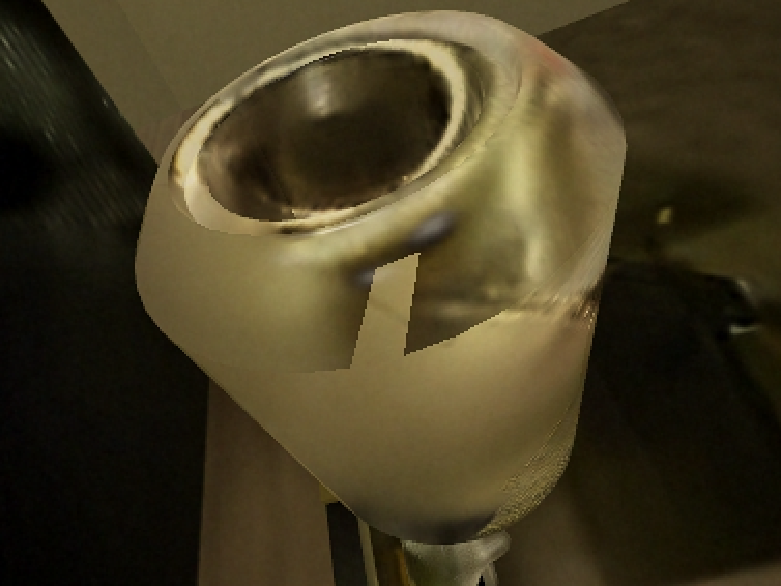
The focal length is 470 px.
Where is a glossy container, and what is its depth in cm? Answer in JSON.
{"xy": [373, 272], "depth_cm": 10.2}
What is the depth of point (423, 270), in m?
0.101
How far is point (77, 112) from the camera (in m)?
0.283
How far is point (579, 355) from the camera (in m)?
0.152
